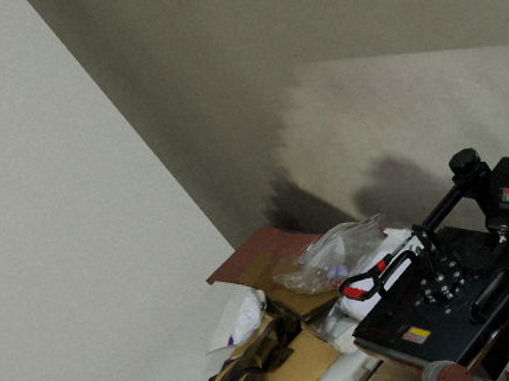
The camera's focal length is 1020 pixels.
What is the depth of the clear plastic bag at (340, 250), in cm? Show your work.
Actual span ≈ 35.6 cm
Edges: (295, 293), (380, 214)
Apparent span = √((380 - 295)² + (293 - 214)²) = 116 px
Distance = focal length × actual span / apparent span = 1020 × 35.6 / 116 = 313.0 cm
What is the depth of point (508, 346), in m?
2.382
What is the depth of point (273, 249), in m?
3.583
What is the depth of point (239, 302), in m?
3.084
